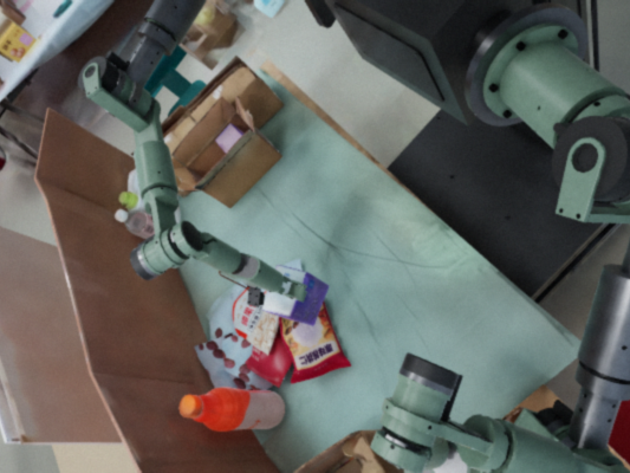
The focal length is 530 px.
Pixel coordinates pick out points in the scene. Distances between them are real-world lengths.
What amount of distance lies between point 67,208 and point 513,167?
1.115 metres

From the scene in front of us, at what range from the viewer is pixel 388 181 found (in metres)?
1.320

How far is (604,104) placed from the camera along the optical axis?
58.0 cm

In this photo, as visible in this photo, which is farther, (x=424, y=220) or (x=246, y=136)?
(x=246, y=136)

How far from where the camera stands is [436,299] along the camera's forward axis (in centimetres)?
116.7

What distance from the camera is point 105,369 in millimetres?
1030

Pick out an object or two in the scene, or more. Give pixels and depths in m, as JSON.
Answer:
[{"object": "brown cardboard box", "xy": [232, 166], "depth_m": 1.421}, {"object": "red snack packet", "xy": [279, 367], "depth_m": 1.249}, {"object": "white snack sachet", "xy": [213, 363], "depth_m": 1.315}, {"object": "orange drink bottle", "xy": [253, 410], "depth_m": 1.137}]

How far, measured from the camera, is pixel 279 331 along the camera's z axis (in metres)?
1.269

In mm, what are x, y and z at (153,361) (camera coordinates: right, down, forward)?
(-358, 276, 1169)

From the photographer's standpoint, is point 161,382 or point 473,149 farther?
point 473,149

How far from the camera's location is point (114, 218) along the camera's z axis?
1464mm

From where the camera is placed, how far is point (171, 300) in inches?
55.23

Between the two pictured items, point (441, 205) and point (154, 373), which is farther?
point (441, 205)

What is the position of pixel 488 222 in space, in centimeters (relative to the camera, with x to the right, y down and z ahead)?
(43.3, -3.4, 133.7)

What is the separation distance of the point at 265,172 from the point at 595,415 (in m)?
1.056

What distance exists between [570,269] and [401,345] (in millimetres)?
479

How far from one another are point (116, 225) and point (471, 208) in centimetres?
94.4

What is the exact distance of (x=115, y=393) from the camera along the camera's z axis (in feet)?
3.261
